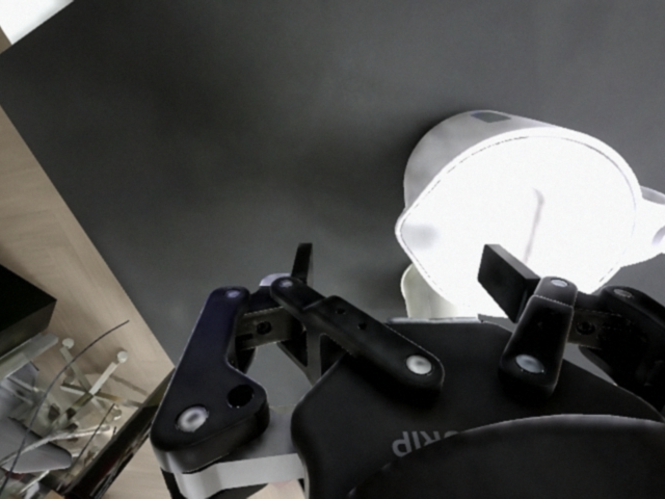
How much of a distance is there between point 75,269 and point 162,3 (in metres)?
1.737

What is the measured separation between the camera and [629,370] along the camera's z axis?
104 mm

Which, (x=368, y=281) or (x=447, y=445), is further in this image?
(x=368, y=281)

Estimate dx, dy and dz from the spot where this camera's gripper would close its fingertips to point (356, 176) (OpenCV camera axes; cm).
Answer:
(-0.6, -8.3, 17.5)

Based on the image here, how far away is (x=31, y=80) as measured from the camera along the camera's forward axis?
38.1cm

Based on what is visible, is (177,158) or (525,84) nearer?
(525,84)

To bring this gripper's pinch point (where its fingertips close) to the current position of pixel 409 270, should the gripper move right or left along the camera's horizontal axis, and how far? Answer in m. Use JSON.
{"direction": "right", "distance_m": 0.060}

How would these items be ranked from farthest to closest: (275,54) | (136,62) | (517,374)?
(136,62) > (275,54) > (517,374)

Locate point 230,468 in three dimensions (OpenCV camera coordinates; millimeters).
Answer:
(-22, 46, 65)

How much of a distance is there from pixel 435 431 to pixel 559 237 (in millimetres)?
155

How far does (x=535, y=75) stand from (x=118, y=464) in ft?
4.786

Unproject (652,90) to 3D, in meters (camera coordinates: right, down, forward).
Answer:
(0.273, -0.135, 0.262)

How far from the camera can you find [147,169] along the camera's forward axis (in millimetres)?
399

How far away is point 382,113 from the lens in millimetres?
313

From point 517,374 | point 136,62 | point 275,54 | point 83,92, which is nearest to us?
point 517,374

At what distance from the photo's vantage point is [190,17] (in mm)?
314

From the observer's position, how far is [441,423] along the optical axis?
0.066 meters

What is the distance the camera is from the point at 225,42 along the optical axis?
1.039ft

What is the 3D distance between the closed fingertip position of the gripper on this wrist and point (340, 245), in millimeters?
216

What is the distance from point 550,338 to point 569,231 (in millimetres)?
120

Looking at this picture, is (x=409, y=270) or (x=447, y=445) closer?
(x=447, y=445)

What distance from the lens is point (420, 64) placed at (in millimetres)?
289

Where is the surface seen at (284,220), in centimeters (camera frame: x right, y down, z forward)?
(-6.0, -3.6, 38.8)

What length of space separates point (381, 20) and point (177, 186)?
301 mm

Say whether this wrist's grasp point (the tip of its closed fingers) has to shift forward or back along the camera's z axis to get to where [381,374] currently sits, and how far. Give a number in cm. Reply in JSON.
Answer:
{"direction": "back", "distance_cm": 9.6}

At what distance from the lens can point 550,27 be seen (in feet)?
0.849

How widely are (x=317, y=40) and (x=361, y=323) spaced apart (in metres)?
0.309
